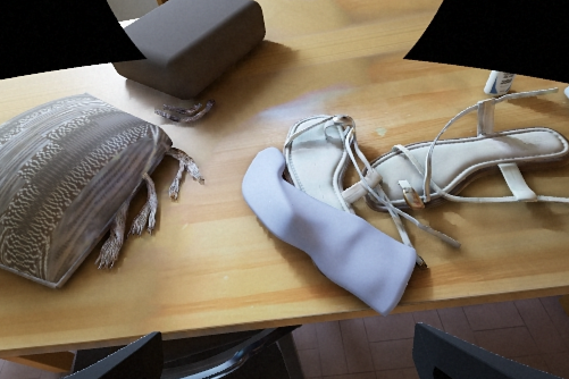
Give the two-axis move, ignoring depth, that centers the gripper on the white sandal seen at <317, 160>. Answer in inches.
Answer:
2.1 inches right and 0.6 inches up should do it.
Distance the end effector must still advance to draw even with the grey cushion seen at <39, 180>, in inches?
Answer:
11.5 inches along the approach axis.
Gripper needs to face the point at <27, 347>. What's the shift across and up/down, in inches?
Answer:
Shift it 10.6 inches left and 6.6 inches down.
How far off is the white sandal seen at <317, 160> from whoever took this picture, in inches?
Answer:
The camera is 17.3 inches from the white sandal seen at <317, 160>.
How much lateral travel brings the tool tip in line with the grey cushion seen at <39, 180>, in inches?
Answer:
11.6 inches left, approximately.
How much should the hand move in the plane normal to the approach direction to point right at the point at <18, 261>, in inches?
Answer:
Aligning the claw with the point at <18, 261> in the end effector's frame takes 12.3 inches left and 3.8 inches down.
